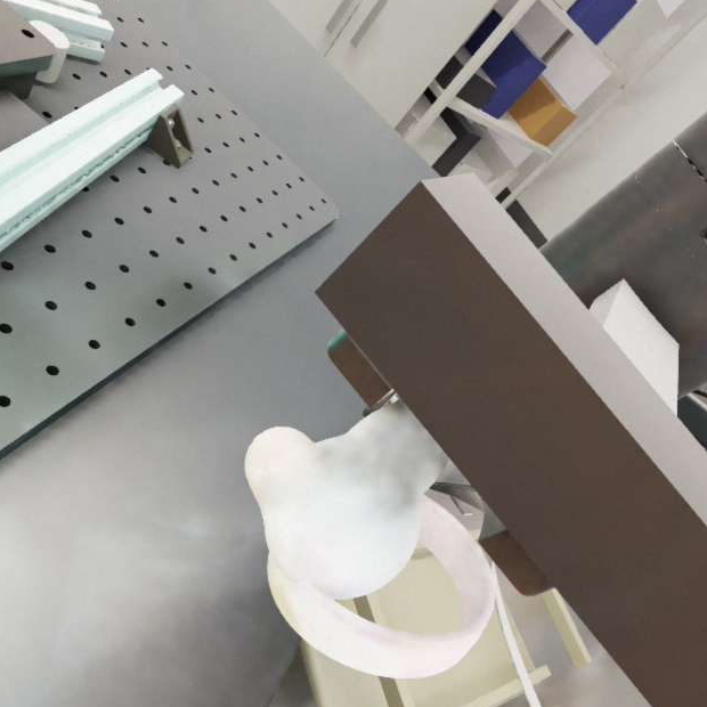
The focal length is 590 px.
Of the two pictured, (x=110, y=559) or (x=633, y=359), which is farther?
(x=110, y=559)

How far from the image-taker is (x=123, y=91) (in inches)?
14.39

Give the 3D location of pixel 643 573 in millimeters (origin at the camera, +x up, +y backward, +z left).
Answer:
(-32, -84, -42)

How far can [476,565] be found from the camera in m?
0.210

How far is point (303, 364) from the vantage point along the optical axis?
380 millimetres

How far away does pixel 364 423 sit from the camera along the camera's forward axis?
0.222 meters

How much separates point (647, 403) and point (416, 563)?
1110 millimetres

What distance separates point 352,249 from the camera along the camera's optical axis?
20.30 inches

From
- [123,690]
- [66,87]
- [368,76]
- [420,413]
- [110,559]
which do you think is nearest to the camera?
[420,413]

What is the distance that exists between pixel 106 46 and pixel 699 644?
49.3 centimetres

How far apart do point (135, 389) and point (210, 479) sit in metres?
0.057

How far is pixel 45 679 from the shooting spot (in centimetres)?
19.5

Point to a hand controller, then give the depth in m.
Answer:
(314,509), 0.173 m

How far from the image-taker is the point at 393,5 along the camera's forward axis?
1.627m

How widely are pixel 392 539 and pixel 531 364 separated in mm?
117

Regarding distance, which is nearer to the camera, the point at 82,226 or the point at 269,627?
the point at 269,627

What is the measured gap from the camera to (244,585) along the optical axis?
26.0 cm

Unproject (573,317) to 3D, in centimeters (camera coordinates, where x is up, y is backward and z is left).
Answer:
(0.6, -9.3, -3.5)
